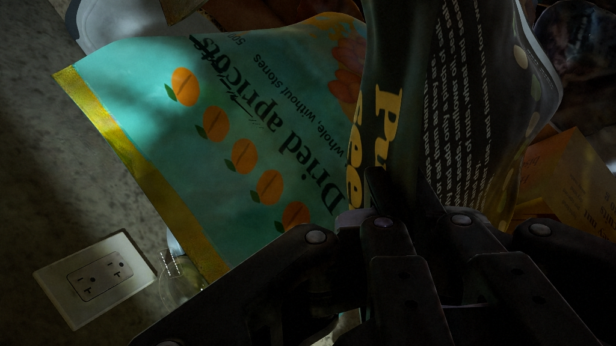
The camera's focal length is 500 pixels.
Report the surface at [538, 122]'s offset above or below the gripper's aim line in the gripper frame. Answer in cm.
down 1.1cm
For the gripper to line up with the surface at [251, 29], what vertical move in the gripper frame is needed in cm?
up 1.0cm
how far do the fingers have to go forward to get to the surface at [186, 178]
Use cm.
about 15.0cm
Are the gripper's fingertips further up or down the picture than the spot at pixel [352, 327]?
up
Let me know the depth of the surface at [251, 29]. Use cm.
about 48.7cm
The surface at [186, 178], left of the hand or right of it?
left
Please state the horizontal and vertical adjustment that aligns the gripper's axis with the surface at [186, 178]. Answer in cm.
left 10.5cm; down 6.1cm
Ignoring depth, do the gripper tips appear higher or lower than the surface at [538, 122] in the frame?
lower
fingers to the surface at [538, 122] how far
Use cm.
about 15.2cm
